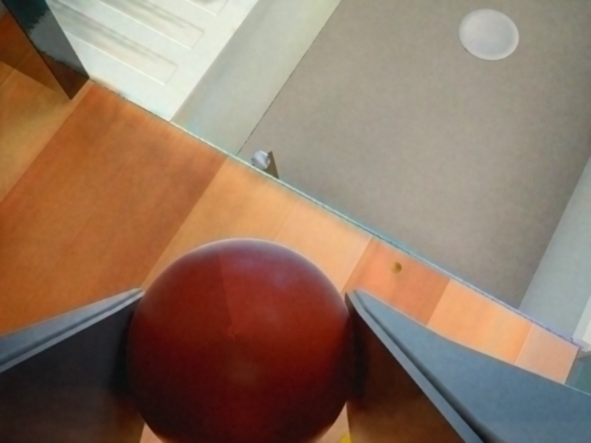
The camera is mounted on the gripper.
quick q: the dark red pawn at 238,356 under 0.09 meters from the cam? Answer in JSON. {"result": true}
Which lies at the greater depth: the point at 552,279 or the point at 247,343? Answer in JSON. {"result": "point at 552,279"}
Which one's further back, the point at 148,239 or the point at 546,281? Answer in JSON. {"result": "point at 546,281"}
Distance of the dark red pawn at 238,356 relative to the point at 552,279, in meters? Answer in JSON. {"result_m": 0.239}
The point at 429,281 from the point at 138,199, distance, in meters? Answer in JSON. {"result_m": 0.106}
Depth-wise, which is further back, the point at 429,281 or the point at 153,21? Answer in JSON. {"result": "point at 153,21"}
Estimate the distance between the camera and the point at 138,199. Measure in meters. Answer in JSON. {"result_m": 0.226}
